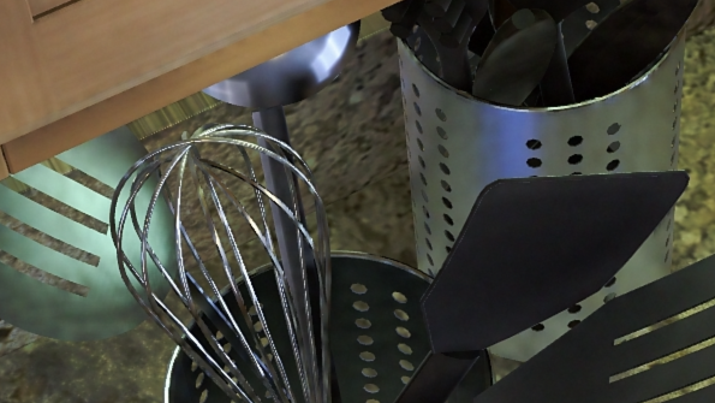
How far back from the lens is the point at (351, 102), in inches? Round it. 40 in
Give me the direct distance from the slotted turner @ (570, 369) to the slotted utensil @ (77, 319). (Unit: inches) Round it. 7 in
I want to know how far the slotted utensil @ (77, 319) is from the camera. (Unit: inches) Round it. 31 in
